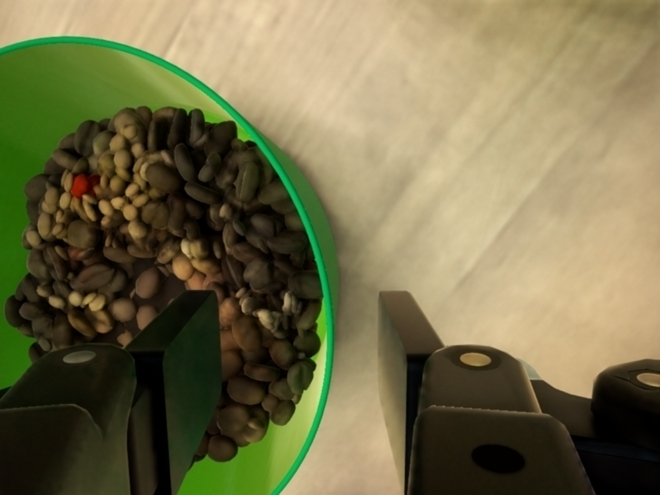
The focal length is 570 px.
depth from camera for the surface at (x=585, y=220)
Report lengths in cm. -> around 14 cm
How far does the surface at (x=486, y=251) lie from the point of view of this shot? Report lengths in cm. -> around 15 cm
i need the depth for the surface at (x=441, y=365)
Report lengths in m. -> around 0.07 m
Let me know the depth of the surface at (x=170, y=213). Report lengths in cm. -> around 15 cm
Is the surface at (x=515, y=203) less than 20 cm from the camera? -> yes
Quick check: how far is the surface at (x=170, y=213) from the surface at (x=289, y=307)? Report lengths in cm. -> around 4 cm
